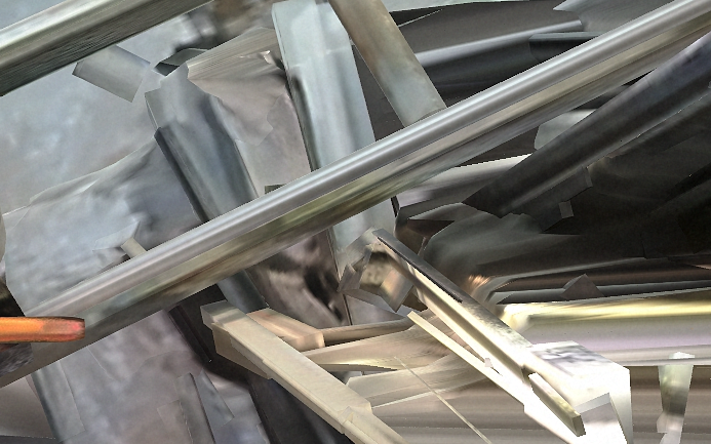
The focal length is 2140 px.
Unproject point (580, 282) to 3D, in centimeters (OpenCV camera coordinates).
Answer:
(15.4, 4.1, 146.3)

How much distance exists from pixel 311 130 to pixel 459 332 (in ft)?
2.022

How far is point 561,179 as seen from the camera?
1546 mm

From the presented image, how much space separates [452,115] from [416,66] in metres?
0.076

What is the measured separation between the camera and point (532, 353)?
121.9 centimetres

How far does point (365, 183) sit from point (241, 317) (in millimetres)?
163

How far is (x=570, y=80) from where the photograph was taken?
1770 millimetres

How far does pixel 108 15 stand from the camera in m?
1.762

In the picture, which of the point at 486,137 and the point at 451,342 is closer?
the point at 451,342

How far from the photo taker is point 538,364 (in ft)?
3.967

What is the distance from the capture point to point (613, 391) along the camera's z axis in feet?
3.753

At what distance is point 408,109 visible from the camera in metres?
1.750

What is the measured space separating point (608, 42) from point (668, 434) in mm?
459

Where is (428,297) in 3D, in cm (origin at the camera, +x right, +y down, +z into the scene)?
(5.6, 5.8, 163.1)

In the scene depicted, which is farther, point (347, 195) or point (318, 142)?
point (318, 142)

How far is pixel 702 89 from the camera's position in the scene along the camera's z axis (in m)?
1.235
